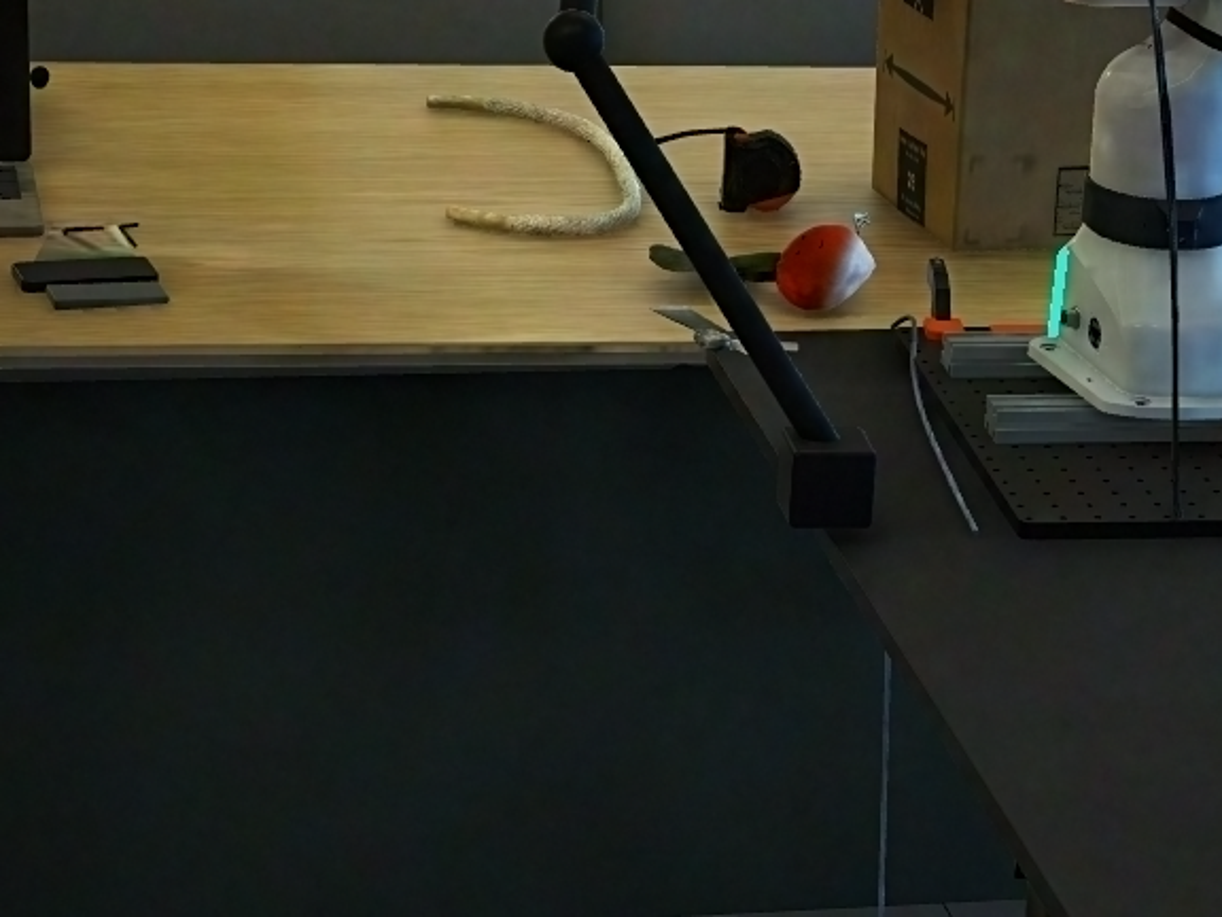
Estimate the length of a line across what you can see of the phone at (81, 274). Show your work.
True span ≈ 11.8 cm
Endpoints: (13, 278), (156, 270)
Span in the image = √((156 − 13)² + (278 − 270)²) = 143 px
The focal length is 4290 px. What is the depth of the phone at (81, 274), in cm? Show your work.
Distance from the camera = focal length × true span / span in the image = 4290 × 11.8 / 143 = 354.0 cm
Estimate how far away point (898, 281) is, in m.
3.708
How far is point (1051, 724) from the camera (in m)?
2.717
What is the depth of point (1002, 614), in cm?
289.5
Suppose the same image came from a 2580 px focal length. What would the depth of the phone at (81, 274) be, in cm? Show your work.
Distance from the camera = focal length × true span / span in the image = 2580 × 11.8 / 143 = 212.9 cm
